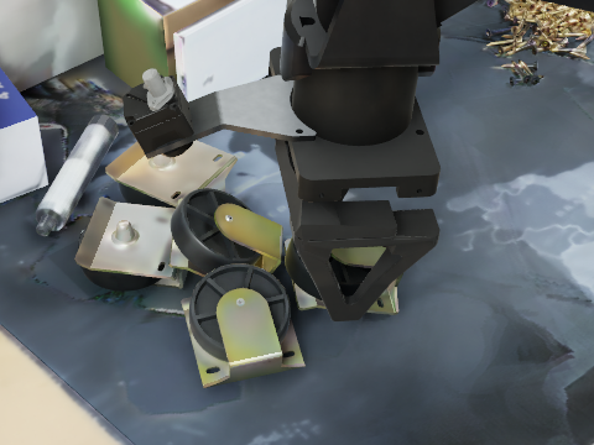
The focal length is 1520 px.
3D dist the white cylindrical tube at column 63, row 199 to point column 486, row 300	23.3 cm
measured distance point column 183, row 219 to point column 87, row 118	15.8 cm
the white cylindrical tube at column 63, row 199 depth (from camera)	82.1 cm
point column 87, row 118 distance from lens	89.9 cm
